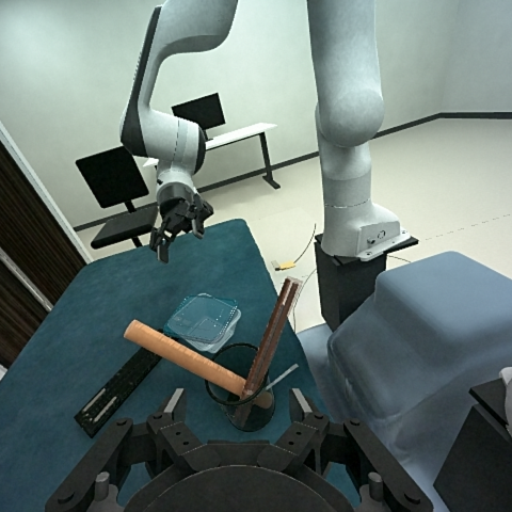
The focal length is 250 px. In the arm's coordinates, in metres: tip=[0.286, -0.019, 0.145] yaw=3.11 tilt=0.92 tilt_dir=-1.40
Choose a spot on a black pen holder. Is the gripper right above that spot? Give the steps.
Black pen holder: at (260, 410)
Where the gripper would land: (283, 493)
Offset right in the picture ≈ -0.013 m
Offset up in the picture ≈ 0.079 m
Picture right, in the arm's axes = (cos(yaw), sin(yaw)) = (cos(3.11), sin(3.11)) = (-1.000, 0.032)
Picture up, in the arm's axes = (-sin(yaw), cos(yaw)) = (-0.032, -1.000)
Move = offset right × picture right + offset up × picture up = -0.013 × (-1.000, 0.032) + 0.079 × (-0.032, -1.000) = (0.010, -0.079) m
New position = tip + move = (0.286, -0.019) + (0.010, -0.079) = (0.296, -0.098) m
Distance to move = √(0.010² + (-0.079)²) = 0.080 m
Lined up (within 0.02 m)? 0.080 ≥ 0.02, so no
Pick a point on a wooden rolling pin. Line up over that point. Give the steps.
Wooden rolling pin: at (180, 358)
Where the gripper would land: (283, 493)
Offset right in the picture ≈ -0.097 m
Offset up in the picture ≈ 0.102 m
Picture right, in the arm's axes = (cos(yaw), sin(yaw)) = (cos(3.11), sin(3.11)) = (-1.000, 0.032)
Picture up, in the arm's axes = (-sin(yaw), cos(yaw)) = (-0.032, -1.000)
Move = offset right × picture right + offset up × picture up = -0.097 × (-1.000, 0.032) + 0.102 × (-0.032, -1.000) = (0.094, -0.105) m
New position = tip + move = (0.286, -0.019) + (0.094, -0.105) = (0.380, -0.124) m
Distance to move = √(0.094² + (-0.105)²) = 0.141 m
Lined up before the move (within 0.02 m)? 0.141 ≥ 0.02, so no
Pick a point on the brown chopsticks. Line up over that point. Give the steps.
Brown chopsticks: at (260, 365)
Where the gripper would land: (283, 493)
Offset right in the picture ≈ 0.003 m
Offset up in the picture ≈ 0.103 m
Picture right, in the arm's axes = (cos(yaw), sin(yaw)) = (cos(3.11), sin(3.11)) = (-1.000, 0.032)
Picture up, in the arm's axes = (-sin(yaw), cos(yaw)) = (-0.032, -1.000)
Move = offset right × picture right + offset up × picture up = 0.003 × (-1.000, 0.032) + 0.103 × (-0.032, -1.000) = (-0.006, -0.103) m
New position = tip + move = (0.286, -0.019) + (-0.006, -0.103) = (0.280, -0.122) m
Distance to move = √((-0.006)² + (-0.103)²) = 0.103 m
Lined up before the move (within 0.02 m)? 0.103 ≥ 0.02, so no
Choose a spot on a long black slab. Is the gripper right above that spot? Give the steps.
Long black slab: at (91, 415)
Where the gripper would land: (283, 493)
Offset right in the picture ≈ -0.333 m
Offset up in the picture ≈ 0.122 m
Picture right, in the arm's axes = (cos(yaw), sin(yaw)) = (cos(3.11), sin(3.11)) = (-1.000, 0.032)
Picture up, in the arm's axes = (-sin(yaw), cos(yaw)) = (-0.032, -1.000)
Move = offset right × picture right + offset up × picture up = -0.333 × (-1.000, 0.032) + 0.122 × (-0.032, -1.000) = (0.329, -0.133) m
New position = tip + move = (0.286, -0.019) + (0.329, -0.133) = (0.615, -0.152) m
Distance to move = √(0.329² + (-0.133)²) = 0.355 m
Lined up (within 0.02 m)? 0.355 ≥ 0.02, so no
